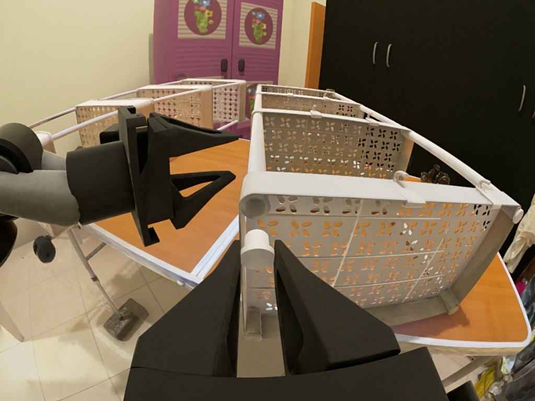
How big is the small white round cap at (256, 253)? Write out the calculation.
True size: about 2.1 cm
Opposite edges: (255, 269), (260, 229)
Apparent size = sqrt((260 - 255)^2 + (269 - 229)^2) = 40 px
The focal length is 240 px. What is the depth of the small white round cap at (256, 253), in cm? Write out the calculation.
Depth = focal length * true size / apparent size = 240 * 2.1 / 40 = 12.6 cm
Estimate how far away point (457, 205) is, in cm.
19.1
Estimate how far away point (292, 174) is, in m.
0.17
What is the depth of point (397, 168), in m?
0.46
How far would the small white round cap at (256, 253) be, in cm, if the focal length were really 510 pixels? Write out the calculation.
Depth = focal length * true size / apparent size = 510 * 2.1 / 40 = 26.8 cm
